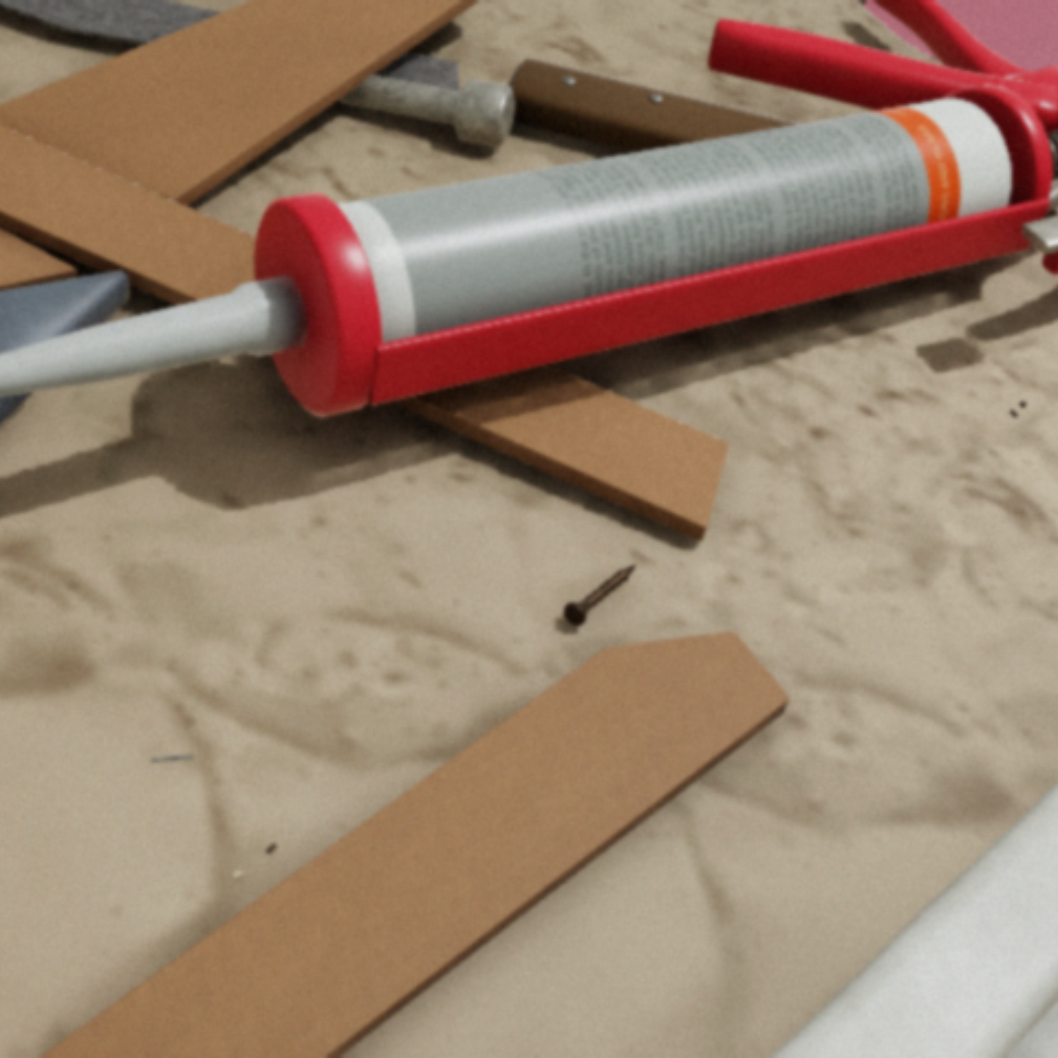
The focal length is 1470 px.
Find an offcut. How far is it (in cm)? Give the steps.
Pixel: (318, 968)
Endpoints: (372, 818), (471, 955)
Size in pixels = sqrt((471 - 372)^2 + (955 - 818)^2) = 169 px
Real size ≈ 3.5 cm
Depth = focal length * real size / size in pixels = 1470 * 3.5 / 169 = 30.4 cm
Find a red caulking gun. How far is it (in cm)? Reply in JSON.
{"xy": [732, 203], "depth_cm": 39.5}
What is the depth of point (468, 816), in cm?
30.9
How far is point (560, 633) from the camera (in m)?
0.354
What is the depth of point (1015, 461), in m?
0.413
